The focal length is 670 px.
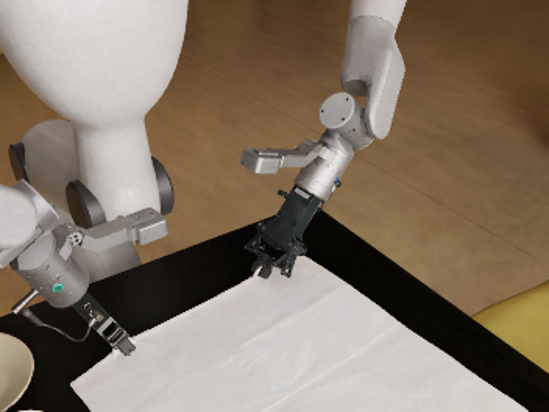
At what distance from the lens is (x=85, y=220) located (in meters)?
1.034

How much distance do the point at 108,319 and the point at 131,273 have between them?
238 mm

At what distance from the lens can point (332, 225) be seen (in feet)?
3.806

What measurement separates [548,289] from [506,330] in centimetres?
13.7

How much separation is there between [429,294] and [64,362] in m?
0.529

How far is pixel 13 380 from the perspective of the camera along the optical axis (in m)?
0.844

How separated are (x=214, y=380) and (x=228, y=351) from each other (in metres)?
0.054

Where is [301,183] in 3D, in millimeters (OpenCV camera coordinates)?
(39, -33, 999)

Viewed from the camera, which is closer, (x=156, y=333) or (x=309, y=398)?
(x=309, y=398)

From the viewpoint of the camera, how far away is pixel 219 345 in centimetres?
89.5

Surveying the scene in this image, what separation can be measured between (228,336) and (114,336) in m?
0.165

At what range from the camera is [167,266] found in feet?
3.497

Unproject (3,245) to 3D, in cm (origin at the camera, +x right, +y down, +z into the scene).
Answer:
(-26.7, 3.9, 64.6)

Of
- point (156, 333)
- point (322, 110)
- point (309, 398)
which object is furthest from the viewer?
point (322, 110)

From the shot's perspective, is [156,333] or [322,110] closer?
[156,333]

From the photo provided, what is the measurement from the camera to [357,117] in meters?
0.983

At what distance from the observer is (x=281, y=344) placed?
90.3 centimetres

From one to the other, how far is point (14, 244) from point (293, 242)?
444mm

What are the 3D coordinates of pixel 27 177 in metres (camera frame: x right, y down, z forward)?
(-0.484, -0.056, 1.284)

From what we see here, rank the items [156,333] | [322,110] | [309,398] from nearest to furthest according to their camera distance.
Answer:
[309,398]
[156,333]
[322,110]

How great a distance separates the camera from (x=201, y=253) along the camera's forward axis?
109.4 centimetres

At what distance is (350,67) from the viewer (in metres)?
1.024
